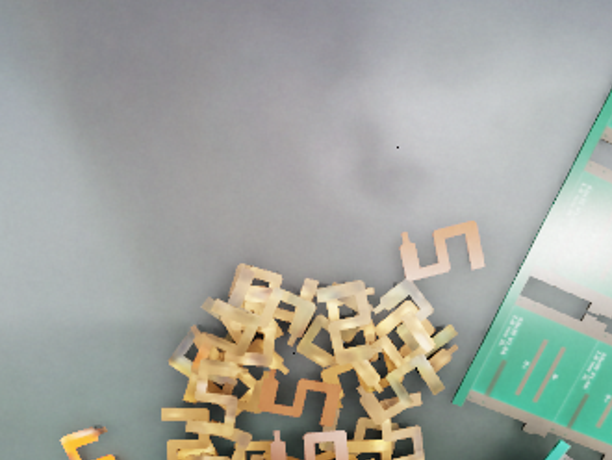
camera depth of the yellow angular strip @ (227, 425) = 16 cm
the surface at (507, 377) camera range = 18 cm
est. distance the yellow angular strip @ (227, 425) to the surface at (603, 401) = 14 cm
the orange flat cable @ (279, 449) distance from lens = 17 cm
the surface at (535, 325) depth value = 17 cm
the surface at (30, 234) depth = 16 cm
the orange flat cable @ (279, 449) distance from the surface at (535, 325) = 10 cm
